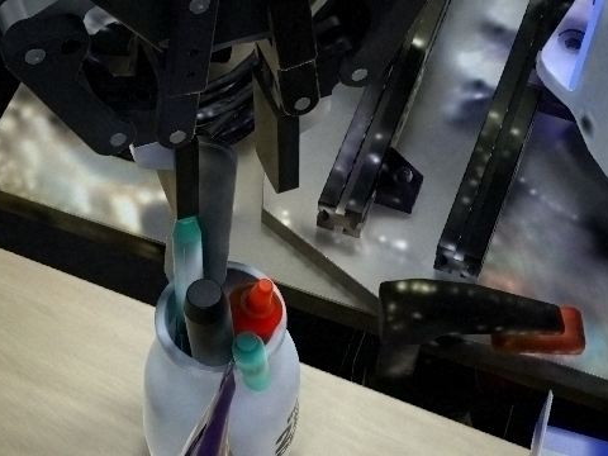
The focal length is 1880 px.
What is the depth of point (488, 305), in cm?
86.8
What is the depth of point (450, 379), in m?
0.936
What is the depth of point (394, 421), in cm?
81.1
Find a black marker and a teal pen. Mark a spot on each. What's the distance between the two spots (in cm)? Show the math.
Black marker: pixel (202, 319), depth: about 67.9 cm
Teal pen: pixel (257, 381), depth: about 71.4 cm
Difference across the image: about 3.2 cm
Depth difference = 71.4 - 67.9 = 3.5 cm
Straight-line distance = sqrt(difference across the image^2 + depth difference^2) = sqrt(3.2^2 + 3.5^2) = 4.7 cm
